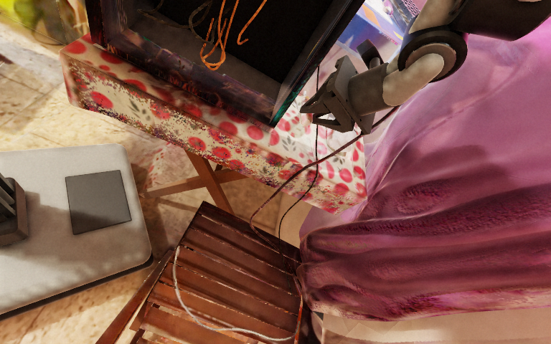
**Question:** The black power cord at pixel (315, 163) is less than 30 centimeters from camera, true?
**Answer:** no

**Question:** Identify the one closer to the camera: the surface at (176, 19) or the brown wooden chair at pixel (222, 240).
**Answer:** the surface at (176, 19)

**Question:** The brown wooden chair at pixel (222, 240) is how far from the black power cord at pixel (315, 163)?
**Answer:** 37.3 centimeters

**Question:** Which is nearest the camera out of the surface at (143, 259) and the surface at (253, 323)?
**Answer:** the surface at (253, 323)

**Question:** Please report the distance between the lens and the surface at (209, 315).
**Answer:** 52.5 centimeters

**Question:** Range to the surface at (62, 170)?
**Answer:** 73.9 centimeters

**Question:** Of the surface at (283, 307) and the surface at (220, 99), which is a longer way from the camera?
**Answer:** the surface at (283, 307)

